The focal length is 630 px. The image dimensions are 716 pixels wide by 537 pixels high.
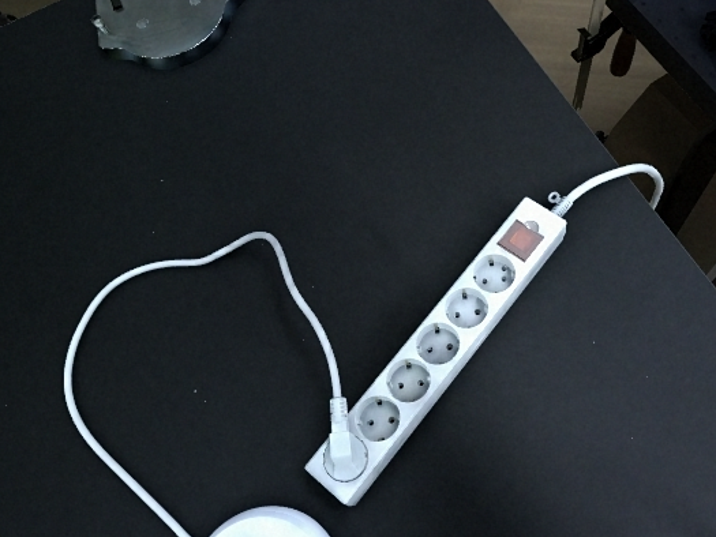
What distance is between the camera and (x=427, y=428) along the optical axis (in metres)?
0.567

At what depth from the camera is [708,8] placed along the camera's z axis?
2.221 ft

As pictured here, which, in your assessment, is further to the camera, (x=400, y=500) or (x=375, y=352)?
(x=375, y=352)

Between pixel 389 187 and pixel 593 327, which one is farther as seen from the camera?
pixel 389 187

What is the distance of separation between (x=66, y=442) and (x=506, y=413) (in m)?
0.423

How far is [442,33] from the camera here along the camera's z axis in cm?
74.1

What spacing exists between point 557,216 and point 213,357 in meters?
0.363

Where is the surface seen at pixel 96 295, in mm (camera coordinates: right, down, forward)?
(-274, 28, 694)

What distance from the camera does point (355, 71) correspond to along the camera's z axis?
74.4 cm

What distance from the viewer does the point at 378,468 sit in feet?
1.760

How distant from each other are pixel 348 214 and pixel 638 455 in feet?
1.205

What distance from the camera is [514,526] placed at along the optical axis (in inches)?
20.44

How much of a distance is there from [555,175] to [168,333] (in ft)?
1.413

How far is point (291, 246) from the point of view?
0.670 m

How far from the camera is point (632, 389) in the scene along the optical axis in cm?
54.1

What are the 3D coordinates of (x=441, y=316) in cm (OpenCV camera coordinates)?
(7.6, 4.4, 56.2)

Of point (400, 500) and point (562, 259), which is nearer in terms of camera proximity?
point (400, 500)
